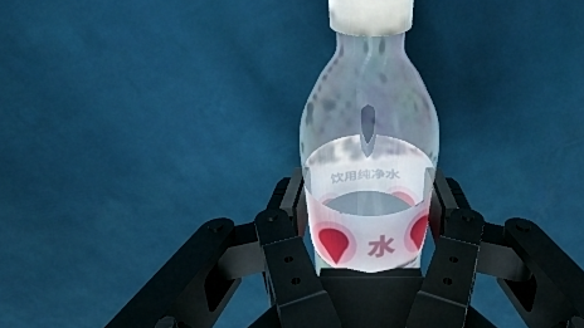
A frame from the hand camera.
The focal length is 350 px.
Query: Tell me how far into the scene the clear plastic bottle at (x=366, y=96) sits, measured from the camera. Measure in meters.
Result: 0.122 m.
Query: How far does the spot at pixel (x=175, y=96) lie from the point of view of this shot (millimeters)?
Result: 196 mm.
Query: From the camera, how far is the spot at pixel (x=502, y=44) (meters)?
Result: 0.146 m.
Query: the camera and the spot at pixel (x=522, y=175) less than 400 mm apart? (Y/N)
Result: Y.
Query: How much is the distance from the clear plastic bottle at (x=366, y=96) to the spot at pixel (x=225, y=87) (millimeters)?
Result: 89 mm.
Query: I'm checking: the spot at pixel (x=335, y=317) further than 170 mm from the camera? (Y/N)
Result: N.
